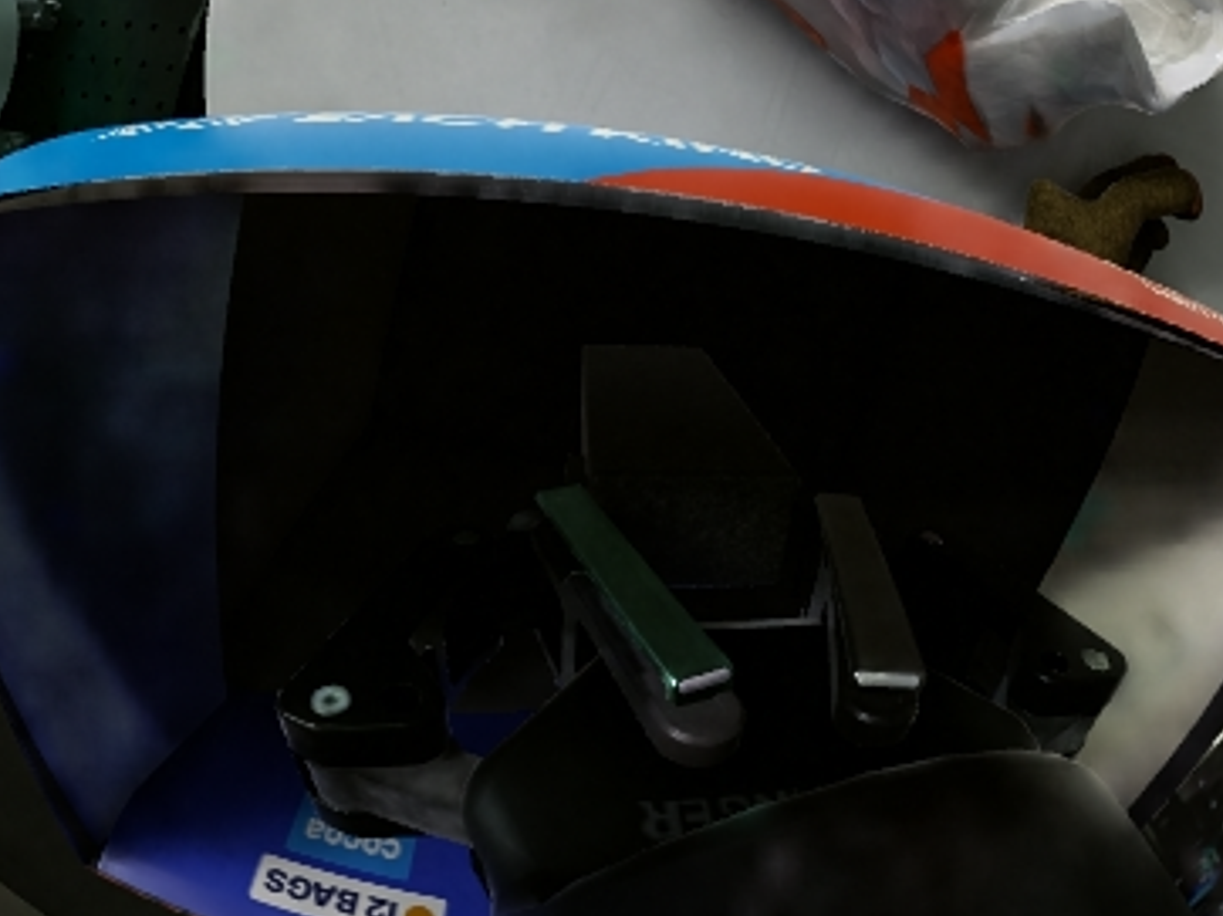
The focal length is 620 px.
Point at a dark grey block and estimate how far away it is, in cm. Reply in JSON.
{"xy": [643, 424], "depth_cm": 16.7}
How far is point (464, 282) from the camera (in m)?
0.264
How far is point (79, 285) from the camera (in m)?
0.067
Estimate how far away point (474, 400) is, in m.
0.284
